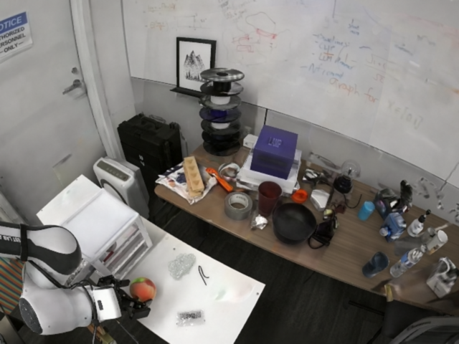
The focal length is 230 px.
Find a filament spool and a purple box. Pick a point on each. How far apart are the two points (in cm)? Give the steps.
Filament spool: at (215, 130), depth ≈ 109.4 cm
Purple box: at (275, 153), depth ≈ 79.5 cm
Gap across the image ≈ 26.8 cm
Depth gap = 109.4 − 79.5 = 29.9 cm
Straight-line distance = √(gap across the image² + depth gap²) = √(26.8² + 29.9²) = 40.2 cm
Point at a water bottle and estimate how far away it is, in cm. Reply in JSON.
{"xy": [404, 263], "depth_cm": 61.8}
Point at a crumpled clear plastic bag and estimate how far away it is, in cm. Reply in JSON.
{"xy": [183, 266], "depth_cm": 63.1}
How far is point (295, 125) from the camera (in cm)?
116.3
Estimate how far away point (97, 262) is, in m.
0.48
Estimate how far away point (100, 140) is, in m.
1.66
